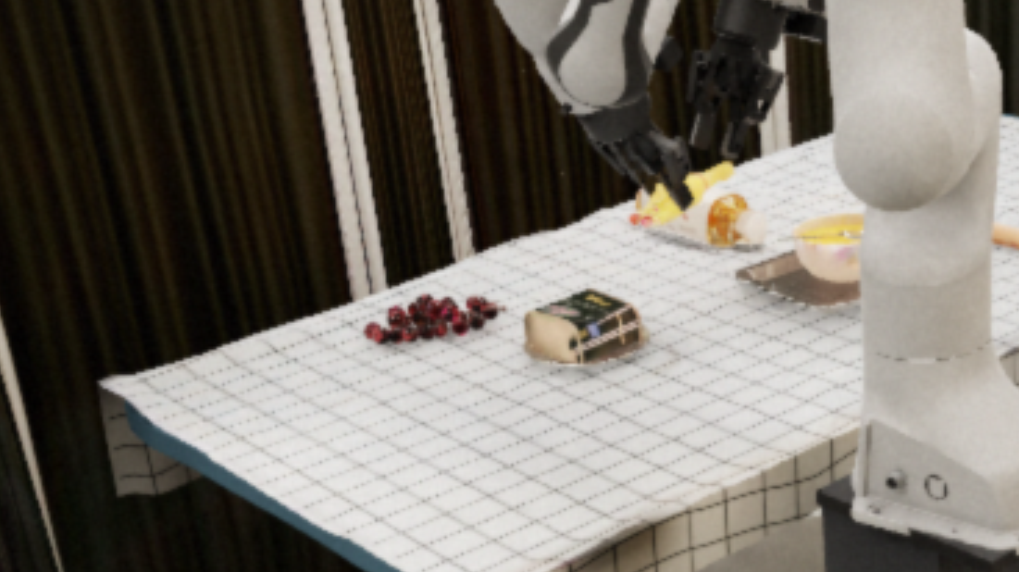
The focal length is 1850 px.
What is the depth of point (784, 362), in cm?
193.1
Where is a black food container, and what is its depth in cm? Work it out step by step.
Position in the image: (576, 342)
Opposite edges: (530, 347), (635, 306)
Span in the image = √((635 - 530)² + (347 - 306)²) = 113 px
Physical span ≈ 12.2 cm
Distance from the camera = focal length × physical span / span in the image = 1850 × 12.2 / 113 = 199.7 cm
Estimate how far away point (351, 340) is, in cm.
209.1
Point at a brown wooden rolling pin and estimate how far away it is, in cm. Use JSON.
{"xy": [1017, 240], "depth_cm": 216.2}
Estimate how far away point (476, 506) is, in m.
1.686
